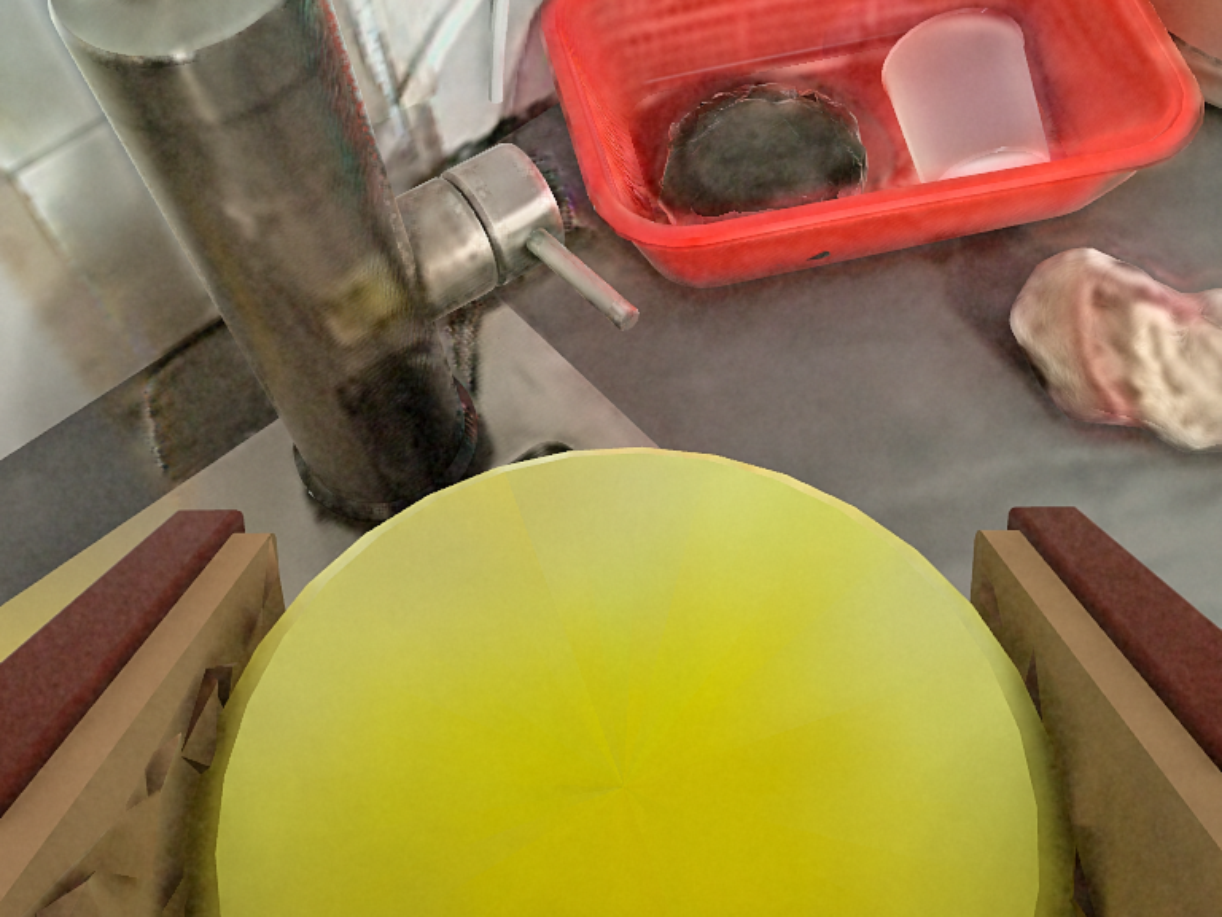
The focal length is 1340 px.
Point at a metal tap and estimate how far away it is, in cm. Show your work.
Pixel: (333, 316)
Edges: (195, 273), (386, 169)
Size in the image = √((386 − 195)² + (273 − 169)²) = 217 px
Physical size ≈ 5.5 cm
Distance from the camera = focal length × physical size / size in the image = 1340 × 5.5 / 217 = 34.0 cm
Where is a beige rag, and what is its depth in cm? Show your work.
Pixel: (1101, 343)
Edges: (1103, 423), (1147, 273)
Size in the image = √((1147 − 1103)² + (423 − 273)²) = 156 px
Physical size ≈ 5.1 cm
Distance from the camera = focal length × physical size / size in the image = 1340 × 5.1 / 156 = 43.8 cm
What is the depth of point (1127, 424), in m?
0.446
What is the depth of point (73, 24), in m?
0.271
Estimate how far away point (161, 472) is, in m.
0.469
